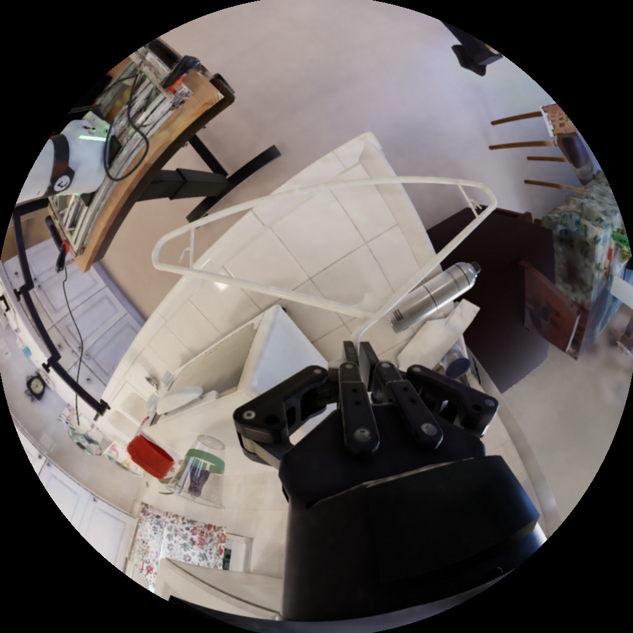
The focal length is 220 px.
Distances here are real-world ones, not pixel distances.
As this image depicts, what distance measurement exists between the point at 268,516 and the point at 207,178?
1.278 meters

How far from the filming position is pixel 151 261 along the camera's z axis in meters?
1.248

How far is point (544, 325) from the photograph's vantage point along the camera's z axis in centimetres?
51.4

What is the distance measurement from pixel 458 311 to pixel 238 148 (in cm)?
128.9

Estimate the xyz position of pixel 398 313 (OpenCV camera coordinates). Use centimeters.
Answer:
(13.8, -0.6, 35.6)

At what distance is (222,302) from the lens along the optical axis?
1.304 feet

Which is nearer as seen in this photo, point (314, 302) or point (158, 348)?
point (314, 302)

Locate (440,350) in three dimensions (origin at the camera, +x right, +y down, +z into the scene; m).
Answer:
(0.262, 0.071, 0.414)

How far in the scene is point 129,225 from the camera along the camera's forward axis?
43.27 inches

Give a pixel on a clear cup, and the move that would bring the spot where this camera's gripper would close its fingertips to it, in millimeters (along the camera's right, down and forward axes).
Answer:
(198, 462), offset (-196, 176, 62)

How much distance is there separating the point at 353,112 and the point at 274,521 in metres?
1.809

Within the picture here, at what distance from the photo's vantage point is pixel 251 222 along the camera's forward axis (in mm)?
321

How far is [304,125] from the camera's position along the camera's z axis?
0.870 metres

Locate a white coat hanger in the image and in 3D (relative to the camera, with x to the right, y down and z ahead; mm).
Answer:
[375,305], at (46, -9, 169)

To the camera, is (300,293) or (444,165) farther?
(444,165)

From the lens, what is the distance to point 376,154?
0.263 metres

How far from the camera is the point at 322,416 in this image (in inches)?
12.12

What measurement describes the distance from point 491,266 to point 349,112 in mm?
1042

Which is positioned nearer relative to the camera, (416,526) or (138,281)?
(416,526)
